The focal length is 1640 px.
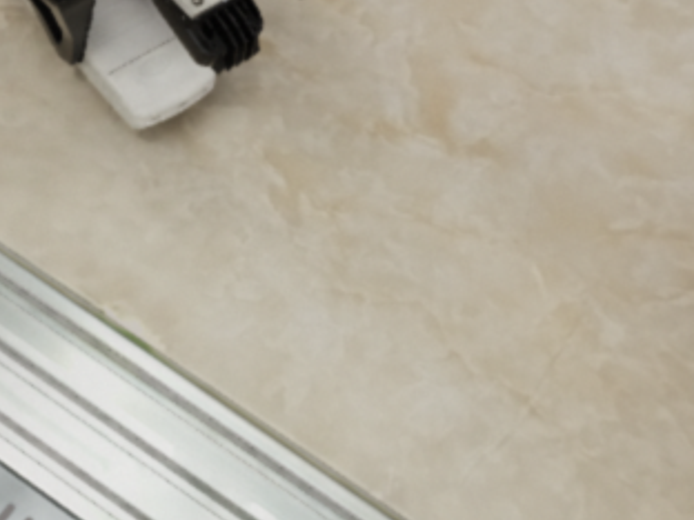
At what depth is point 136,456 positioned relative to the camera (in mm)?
793

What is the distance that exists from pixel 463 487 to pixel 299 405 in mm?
88

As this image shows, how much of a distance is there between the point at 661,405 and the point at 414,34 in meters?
0.245

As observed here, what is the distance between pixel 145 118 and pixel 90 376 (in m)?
0.136

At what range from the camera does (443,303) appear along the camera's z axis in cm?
84.7

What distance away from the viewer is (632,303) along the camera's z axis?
862mm

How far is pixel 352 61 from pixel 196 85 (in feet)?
0.338

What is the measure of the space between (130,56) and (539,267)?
0.238 meters

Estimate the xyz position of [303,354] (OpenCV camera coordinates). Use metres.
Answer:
(-0.022, 0.047, 0.822)

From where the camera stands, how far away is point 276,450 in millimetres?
796

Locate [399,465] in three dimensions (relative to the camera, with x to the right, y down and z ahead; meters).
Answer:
(0.025, 0.100, 0.802)

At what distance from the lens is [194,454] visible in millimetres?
789

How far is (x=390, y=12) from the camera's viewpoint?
3.041 feet

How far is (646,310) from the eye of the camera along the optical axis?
86.2 cm

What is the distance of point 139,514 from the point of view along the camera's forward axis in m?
0.778

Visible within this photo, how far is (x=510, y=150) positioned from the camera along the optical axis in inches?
35.25

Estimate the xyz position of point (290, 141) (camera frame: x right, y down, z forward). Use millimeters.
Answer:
(-30, -64, 879)

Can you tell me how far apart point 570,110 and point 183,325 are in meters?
0.250
